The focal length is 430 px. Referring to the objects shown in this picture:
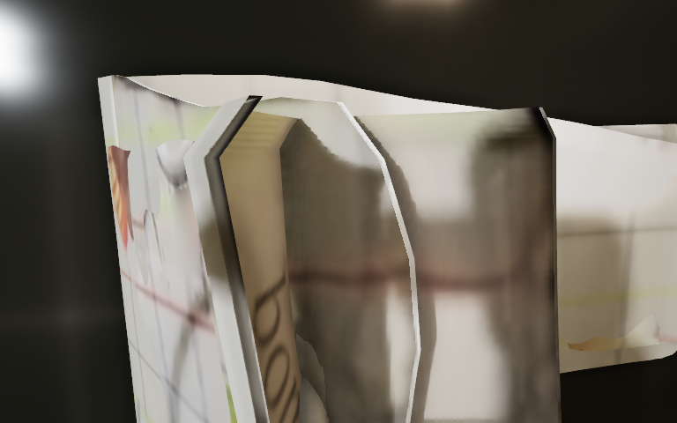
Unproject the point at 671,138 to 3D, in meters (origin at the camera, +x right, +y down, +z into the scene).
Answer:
(0.190, -0.041, 0.243)

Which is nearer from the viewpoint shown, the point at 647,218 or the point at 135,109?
the point at 135,109

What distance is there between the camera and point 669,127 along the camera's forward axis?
0.800 ft

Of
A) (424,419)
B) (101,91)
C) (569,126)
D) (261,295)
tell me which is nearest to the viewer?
(261,295)

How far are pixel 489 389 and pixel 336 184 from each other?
2.12 inches

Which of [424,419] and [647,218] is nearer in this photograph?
[424,419]

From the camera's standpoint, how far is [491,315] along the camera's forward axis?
3.31 inches

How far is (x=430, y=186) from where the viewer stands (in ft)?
0.262

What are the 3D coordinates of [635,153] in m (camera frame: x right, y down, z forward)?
(0.163, -0.032, 0.235)

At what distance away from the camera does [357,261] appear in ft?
0.241

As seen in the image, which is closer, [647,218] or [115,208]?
[115,208]

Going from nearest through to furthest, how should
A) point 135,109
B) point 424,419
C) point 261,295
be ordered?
point 261,295 < point 424,419 < point 135,109

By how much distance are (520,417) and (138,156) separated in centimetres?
13.9

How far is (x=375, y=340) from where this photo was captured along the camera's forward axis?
0.074 metres

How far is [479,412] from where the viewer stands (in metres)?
0.089

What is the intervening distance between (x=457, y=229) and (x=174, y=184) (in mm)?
84

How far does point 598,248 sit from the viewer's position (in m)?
0.242

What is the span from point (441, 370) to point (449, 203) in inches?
1.35

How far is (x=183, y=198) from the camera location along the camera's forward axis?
0.396ft

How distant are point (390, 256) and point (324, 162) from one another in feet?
0.064

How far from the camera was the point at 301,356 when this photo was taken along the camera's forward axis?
0.084m

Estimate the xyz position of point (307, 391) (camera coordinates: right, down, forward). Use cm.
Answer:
(-0.6, 3.5, 8.2)
